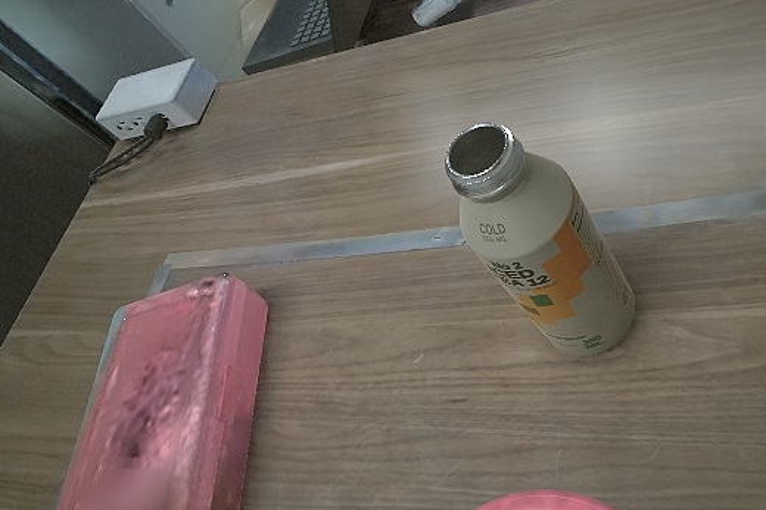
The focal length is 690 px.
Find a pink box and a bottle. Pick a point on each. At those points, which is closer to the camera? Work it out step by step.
Pink box: at (198, 416), depth ≈ 48.9 cm
Bottle: at (544, 230), depth ≈ 34.3 cm
Depths: 34.3 < 48.9
Closer: bottle
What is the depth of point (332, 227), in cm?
62.4
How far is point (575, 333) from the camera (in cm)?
41.8
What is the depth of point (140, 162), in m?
0.841
